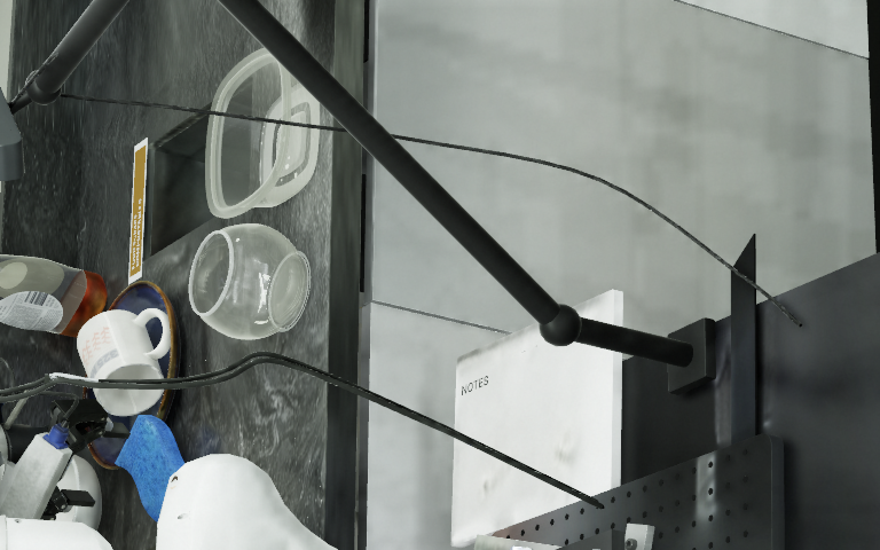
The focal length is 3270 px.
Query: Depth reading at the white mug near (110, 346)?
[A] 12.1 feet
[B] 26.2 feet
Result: [A] 12.1 feet
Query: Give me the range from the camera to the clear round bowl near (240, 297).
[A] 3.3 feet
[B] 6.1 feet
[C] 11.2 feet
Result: [C] 11.2 feet
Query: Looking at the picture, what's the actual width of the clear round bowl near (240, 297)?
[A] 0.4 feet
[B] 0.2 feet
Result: [A] 0.4 feet
